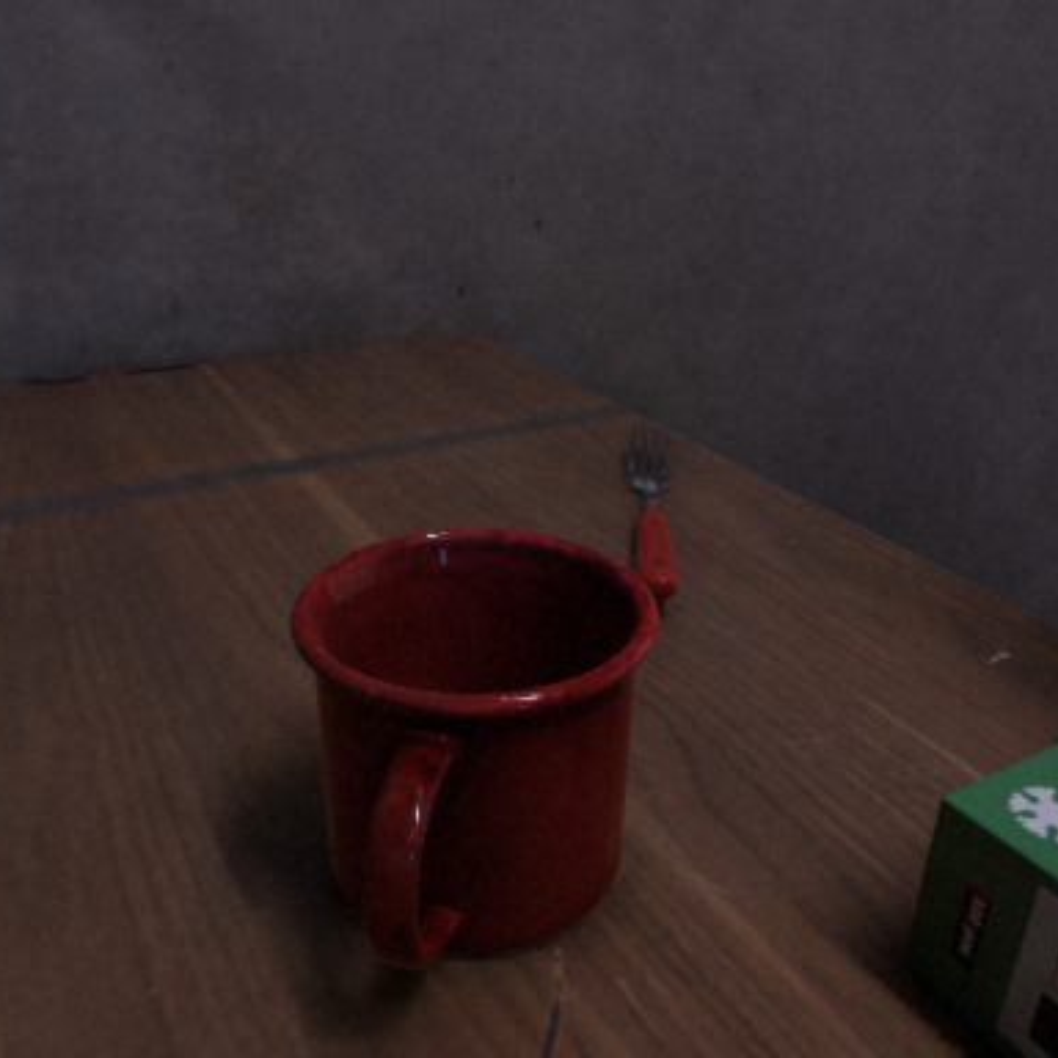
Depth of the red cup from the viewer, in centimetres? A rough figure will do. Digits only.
23
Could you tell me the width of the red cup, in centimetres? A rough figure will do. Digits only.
8
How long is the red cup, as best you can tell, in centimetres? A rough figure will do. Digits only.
11
